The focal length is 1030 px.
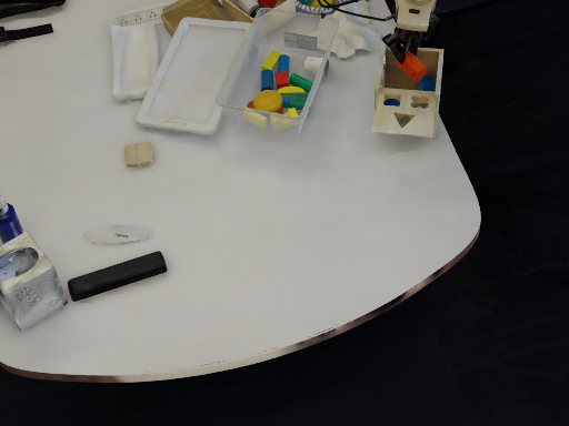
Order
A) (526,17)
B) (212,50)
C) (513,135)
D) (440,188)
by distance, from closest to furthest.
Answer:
(440,188)
(212,50)
(513,135)
(526,17)

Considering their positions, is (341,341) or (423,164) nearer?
(423,164)

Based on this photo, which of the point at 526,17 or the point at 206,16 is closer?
the point at 206,16

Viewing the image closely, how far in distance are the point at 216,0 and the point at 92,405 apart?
1.136m

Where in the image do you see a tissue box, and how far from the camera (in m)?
(19, 283), 1.992 m

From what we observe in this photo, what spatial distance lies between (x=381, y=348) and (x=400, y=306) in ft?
0.494

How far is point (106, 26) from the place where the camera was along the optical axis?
8.668 ft

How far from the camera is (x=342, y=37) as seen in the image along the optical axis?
8.259 feet

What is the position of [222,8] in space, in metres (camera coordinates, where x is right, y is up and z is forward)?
(-0.155, 0.515, 2.593)

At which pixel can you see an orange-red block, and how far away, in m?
(413,70), 2.244 m

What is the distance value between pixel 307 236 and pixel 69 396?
3.327 feet

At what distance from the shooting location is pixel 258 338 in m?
2.038

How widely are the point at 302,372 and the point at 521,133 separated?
3.656ft

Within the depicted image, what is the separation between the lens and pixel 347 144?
234.3cm

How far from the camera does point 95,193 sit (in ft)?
7.531

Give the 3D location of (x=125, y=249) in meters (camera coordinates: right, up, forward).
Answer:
(-0.339, -0.077, 2.195)

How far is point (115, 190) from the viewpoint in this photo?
90.48 inches

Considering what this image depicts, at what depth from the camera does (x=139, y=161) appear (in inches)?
91.79

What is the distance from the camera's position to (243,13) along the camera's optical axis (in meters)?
2.547
